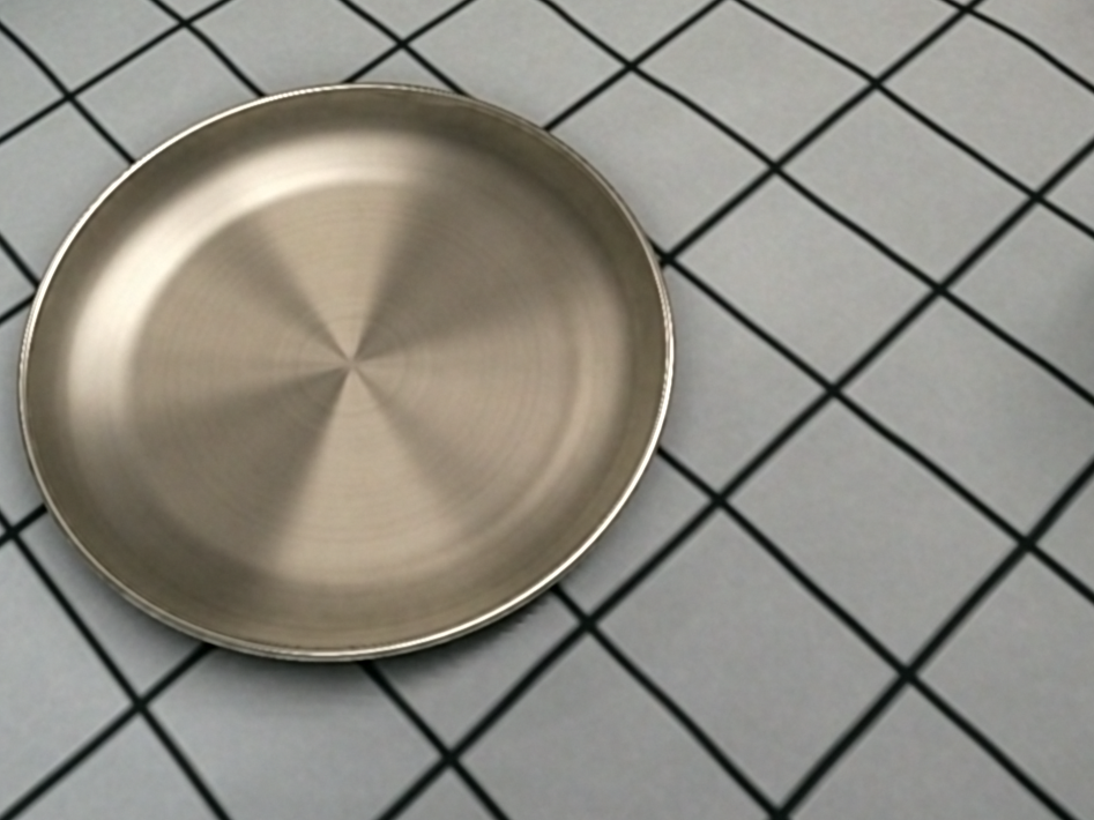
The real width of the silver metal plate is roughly 13.7 centimetres.
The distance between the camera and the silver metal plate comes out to 23.3 centimetres.
